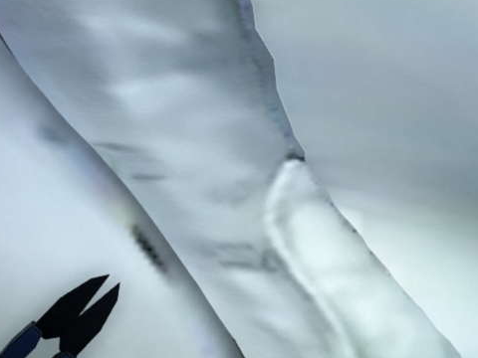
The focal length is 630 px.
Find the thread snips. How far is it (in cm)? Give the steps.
Position in the image: (15, 352)
Endpoints: (39, 319), (79, 352)
Apparent size = sqrt((79 - 39)**2 + (352 - 319)**2) = 52 px
Actual size ~ 2.4 cm
Distance from the camera = focal length * actual size / apparent size = 630 * 2.4 / 52 = 29.1 cm
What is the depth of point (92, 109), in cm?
23.4
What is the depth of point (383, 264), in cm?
26.9
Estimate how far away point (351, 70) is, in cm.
20.9
